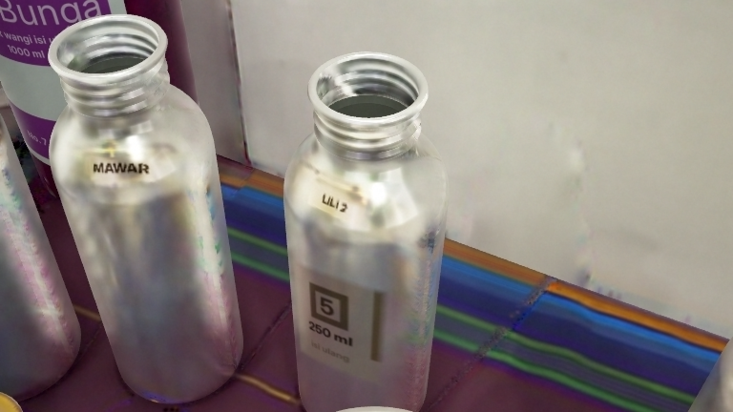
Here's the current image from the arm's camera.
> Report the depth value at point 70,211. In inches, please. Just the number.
10.3
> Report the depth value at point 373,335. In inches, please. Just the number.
10.5
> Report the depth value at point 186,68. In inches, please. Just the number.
15.2
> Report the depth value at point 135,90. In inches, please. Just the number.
9.3
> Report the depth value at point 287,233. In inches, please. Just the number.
10.2
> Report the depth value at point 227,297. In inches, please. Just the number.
12.2
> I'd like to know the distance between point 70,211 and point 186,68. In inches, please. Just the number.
5.6
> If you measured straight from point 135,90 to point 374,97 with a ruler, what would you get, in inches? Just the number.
2.8
